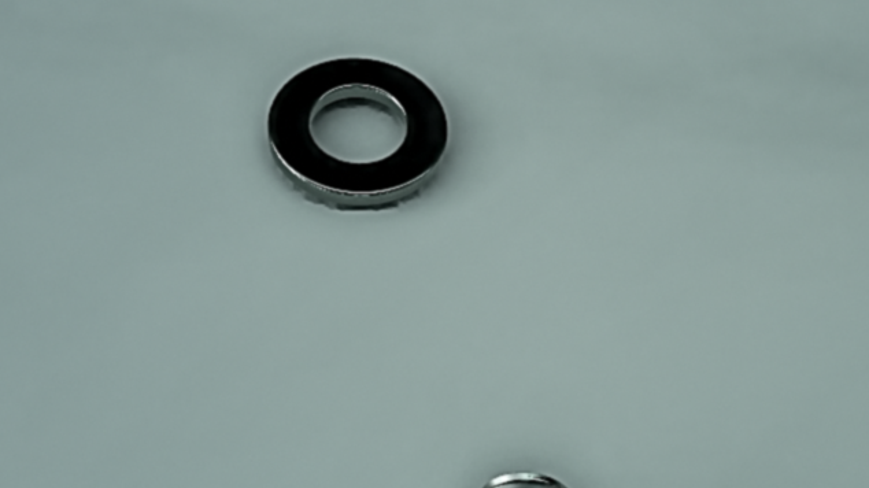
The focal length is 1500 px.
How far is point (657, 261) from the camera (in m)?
0.160
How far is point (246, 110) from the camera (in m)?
0.168
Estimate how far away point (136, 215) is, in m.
0.158
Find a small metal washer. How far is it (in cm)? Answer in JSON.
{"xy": [329, 184], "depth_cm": 15.9}
